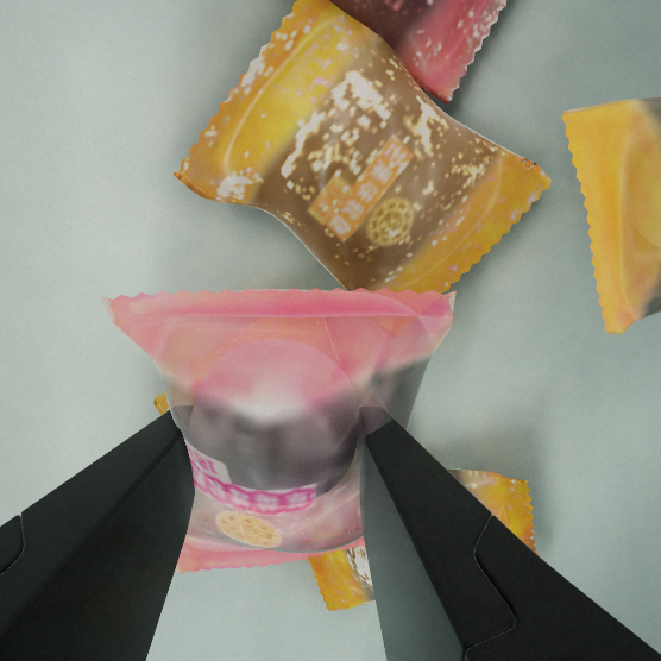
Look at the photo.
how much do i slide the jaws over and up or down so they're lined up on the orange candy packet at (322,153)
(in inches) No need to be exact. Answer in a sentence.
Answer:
The lateral and vertical move bringing the gripper in line with the orange candy packet at (322,153) is 0 inches to the right and 2 inches up.
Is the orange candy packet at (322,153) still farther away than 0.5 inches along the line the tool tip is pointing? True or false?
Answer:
True.
